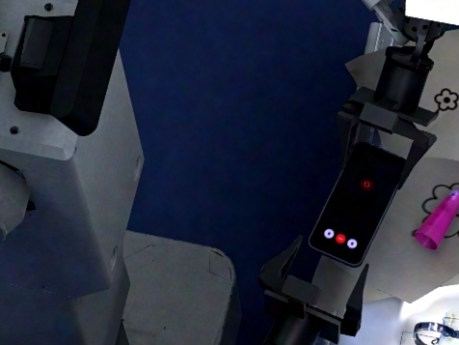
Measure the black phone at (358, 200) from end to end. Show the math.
Physical span ≈ 16.0 cm
Edges: (331, 258), (383, 149)
Span in pixels = √((383 − 331)² + (258 − 149)²) = 121 px
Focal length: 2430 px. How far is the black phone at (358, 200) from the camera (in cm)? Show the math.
Depth = focal length × physical span ÷ span in pixels = 2430 × 16.0 ÷ 121 = 321.3 cm
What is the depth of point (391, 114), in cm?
296.4
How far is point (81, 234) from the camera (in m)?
2.791
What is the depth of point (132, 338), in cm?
372.6
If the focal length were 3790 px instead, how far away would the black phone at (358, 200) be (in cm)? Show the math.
Depth = focal length × physical span ÷ span in pixels = 3790 × 16.0 ÷ 121 = 501.2 cm
